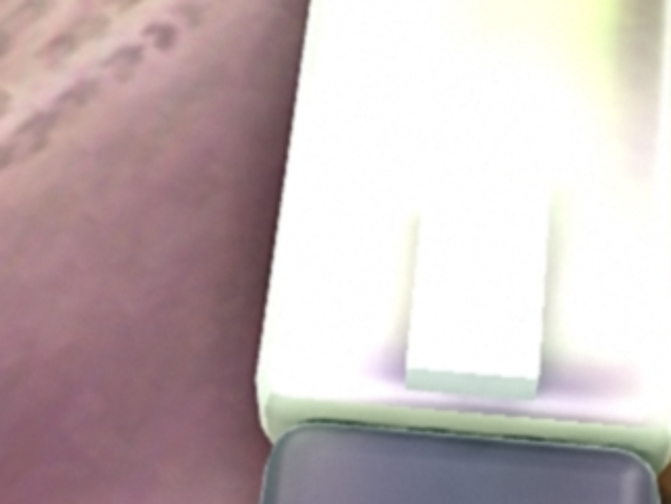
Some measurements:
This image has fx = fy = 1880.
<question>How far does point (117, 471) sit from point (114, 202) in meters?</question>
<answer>Around 0.021 m.</answer>
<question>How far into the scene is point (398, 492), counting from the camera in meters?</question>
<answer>Around 0.112 m.</answer>
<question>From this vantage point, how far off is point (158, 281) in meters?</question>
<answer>Around 0.132 m.</answer>
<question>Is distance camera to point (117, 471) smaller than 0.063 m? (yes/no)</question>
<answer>No.</answer>
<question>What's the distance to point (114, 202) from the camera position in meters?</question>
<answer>Around 0.136 m.</answer>
